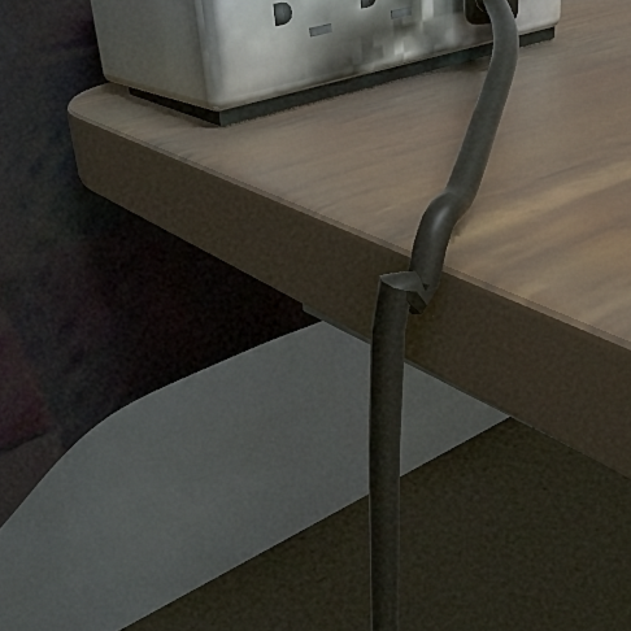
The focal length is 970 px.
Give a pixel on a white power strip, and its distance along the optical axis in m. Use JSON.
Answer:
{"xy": [218, 47], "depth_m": 0.254}

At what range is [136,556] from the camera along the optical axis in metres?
1.274

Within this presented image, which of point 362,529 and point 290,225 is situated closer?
point 290,225

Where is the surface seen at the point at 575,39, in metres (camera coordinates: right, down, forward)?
(0.089, -0.095, 0.331)

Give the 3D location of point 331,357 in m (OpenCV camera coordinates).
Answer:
(0.023, 0.060, 1.378)

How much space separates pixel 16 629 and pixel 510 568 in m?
0.656

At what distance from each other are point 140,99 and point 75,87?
3.5cm

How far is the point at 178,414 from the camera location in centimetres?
124.6

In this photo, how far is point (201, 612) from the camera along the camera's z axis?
1312 millimetres

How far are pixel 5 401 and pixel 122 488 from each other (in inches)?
36.55

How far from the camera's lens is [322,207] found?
0.205 meters

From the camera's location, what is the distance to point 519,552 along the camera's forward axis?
53.90 inches

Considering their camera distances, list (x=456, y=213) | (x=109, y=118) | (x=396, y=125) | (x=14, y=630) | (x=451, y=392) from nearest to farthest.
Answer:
(x=456, y=213)
(x=396, y=125)
(x=109, y=118)
(x=14, y=630)
(x=451, y=392)

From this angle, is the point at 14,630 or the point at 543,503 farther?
the point at 543,503

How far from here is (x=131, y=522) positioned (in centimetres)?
125.3

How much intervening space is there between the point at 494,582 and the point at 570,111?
115.7 centimetres

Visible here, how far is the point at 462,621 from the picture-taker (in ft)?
4.139

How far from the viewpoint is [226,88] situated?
259 mm
